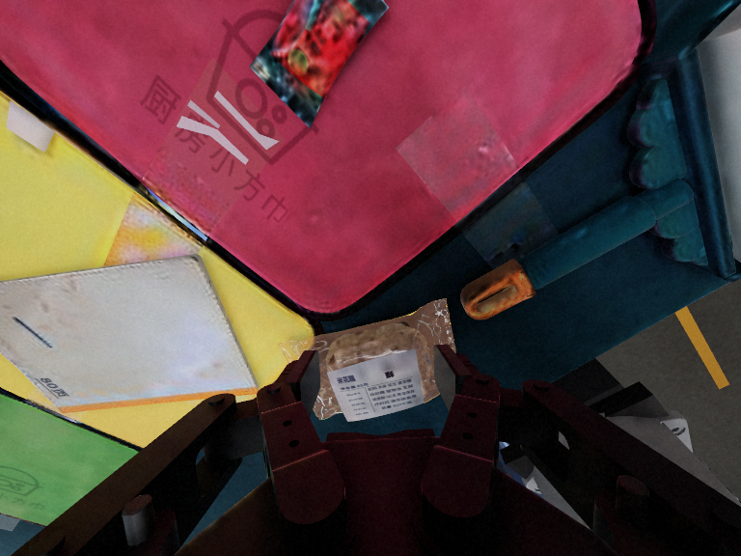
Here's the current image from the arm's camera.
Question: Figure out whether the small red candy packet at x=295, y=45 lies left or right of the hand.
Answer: left

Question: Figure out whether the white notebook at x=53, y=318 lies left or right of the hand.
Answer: left

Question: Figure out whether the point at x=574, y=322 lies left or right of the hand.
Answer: right

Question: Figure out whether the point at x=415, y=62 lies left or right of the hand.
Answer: right

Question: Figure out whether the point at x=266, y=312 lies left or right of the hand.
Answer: left

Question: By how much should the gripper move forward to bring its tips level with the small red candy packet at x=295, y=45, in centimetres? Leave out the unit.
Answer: 1.9

